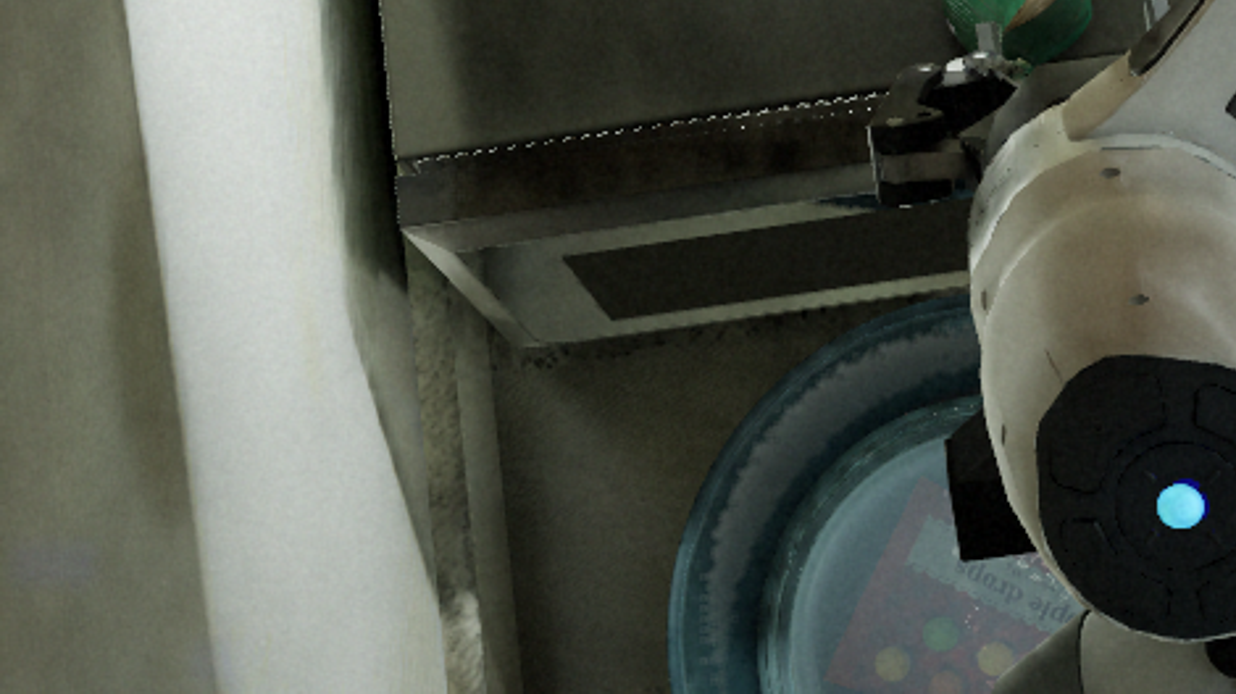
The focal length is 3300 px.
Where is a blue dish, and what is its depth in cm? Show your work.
Location: (803, 419)
Edge pixels: (668, 669), (942, 297)
Size in the image = √((942 − 668)² + (669 − 297)²) = 462 px
True size ≈ 20.2 cm
Distance = focal length × true size ÷ size in the image = 3300 × 20.2 ÷ 462 = 144.3 cm
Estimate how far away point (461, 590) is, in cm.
147.2
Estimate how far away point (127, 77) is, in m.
1.06
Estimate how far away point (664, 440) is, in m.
1.58
